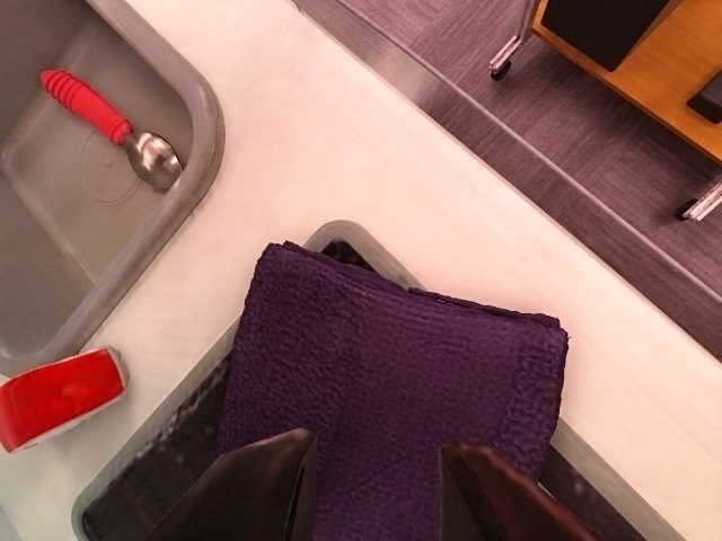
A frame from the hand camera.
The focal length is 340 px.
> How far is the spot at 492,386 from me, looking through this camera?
10 cm.
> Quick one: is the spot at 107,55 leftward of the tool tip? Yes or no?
Yes.
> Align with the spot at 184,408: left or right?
Left.
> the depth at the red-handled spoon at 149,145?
22 cm.
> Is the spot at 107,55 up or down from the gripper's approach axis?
Up.
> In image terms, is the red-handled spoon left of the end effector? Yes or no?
Yes.
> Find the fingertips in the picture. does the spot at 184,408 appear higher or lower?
Higher.
